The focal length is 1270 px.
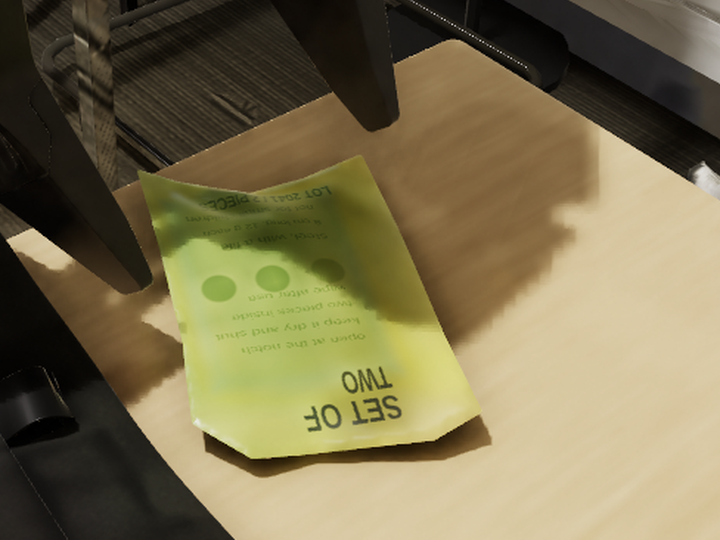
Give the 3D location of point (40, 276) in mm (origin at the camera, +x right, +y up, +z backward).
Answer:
(-78, -2, -310)

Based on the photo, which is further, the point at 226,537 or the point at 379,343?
the point at 379,343

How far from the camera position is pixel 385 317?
0.964 feet

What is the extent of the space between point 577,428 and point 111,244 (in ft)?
0.36

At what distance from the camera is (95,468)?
25.5 centimetres

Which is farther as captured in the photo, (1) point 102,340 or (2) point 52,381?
(1) point 102,340

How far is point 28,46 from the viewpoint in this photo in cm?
25.6

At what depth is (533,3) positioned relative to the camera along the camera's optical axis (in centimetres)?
183.7

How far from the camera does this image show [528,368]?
0.29 metres

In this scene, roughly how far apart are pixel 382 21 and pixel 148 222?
0.260 ft

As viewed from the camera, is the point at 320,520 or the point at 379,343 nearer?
the point at 320,520

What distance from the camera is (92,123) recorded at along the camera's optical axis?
3.906 ft

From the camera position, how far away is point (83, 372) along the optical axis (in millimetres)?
274

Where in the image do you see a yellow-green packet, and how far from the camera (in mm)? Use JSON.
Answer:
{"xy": [354, 340], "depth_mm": 289}

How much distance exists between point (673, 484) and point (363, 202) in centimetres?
10.5

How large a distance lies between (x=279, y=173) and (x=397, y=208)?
0.113ft

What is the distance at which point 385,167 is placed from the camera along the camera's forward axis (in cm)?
34.9

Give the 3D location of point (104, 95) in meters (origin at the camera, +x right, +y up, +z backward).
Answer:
(-0.237, 0.162, -1.175)
